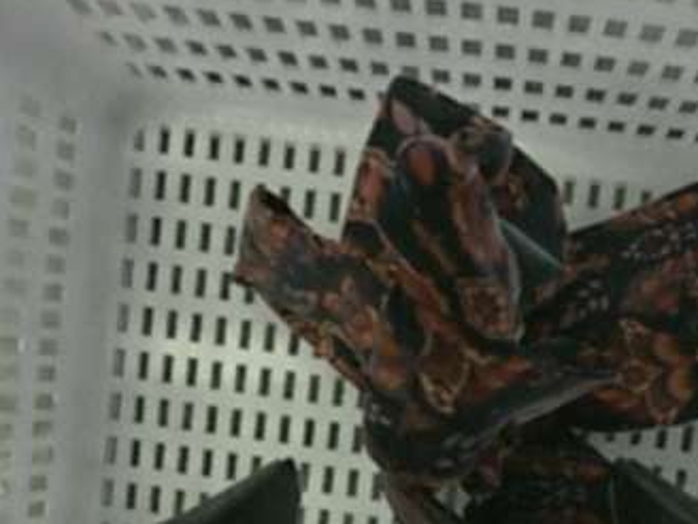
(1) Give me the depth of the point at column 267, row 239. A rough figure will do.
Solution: About 7 inches.
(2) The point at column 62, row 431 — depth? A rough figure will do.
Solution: It's 10 inches away.
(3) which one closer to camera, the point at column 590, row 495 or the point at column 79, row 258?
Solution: The point at column 590, row 495 is nearer the lens.
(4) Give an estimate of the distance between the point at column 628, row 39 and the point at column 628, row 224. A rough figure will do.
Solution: About 2 inches, straight-line.
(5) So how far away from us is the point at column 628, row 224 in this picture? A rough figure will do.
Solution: 7 inches from the camera.
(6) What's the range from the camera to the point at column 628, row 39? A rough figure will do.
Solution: 7 inches, roughly.
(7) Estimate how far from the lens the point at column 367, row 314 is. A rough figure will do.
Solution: About 6 inches.
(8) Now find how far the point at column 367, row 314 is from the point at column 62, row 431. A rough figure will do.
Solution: The distance is about 6 inches.
